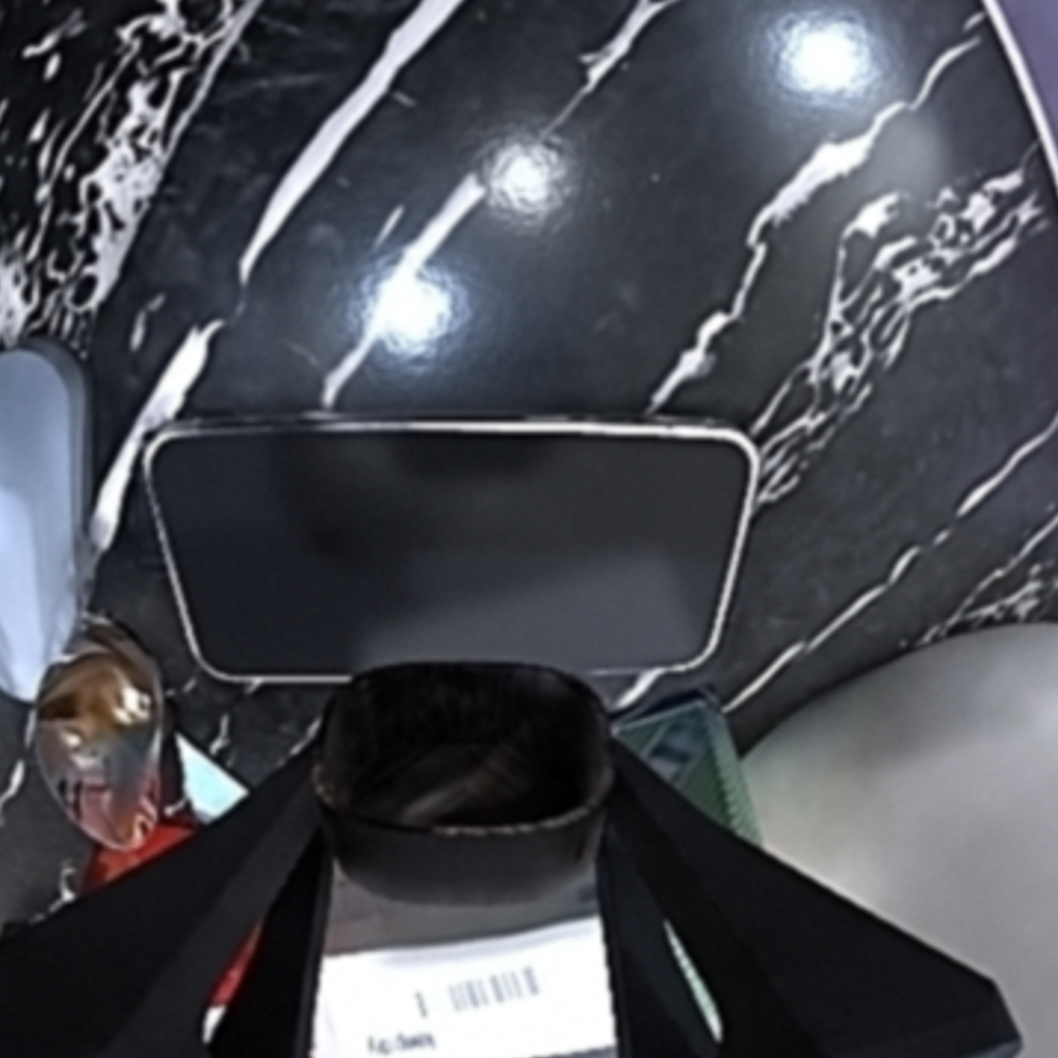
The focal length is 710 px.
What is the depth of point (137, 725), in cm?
18.0
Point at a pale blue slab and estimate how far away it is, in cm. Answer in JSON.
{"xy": [19, 450], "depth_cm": 14.1}
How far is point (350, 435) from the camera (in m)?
0.15
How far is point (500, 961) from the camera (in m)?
0.16
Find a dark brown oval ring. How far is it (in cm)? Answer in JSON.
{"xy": [497, 820], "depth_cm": 11.1}
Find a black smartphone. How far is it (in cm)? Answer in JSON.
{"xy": [341, 565], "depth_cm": 16.8}
